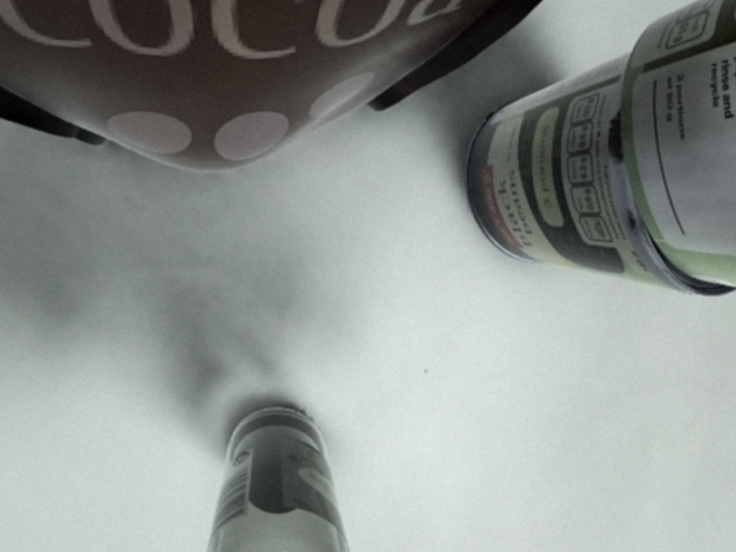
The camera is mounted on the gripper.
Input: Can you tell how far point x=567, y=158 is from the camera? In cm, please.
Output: 13.4 centimetres
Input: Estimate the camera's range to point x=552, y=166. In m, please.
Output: 0.142 metres
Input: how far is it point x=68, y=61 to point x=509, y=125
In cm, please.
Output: 14.8 centimetres
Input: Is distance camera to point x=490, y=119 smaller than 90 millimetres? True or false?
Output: false
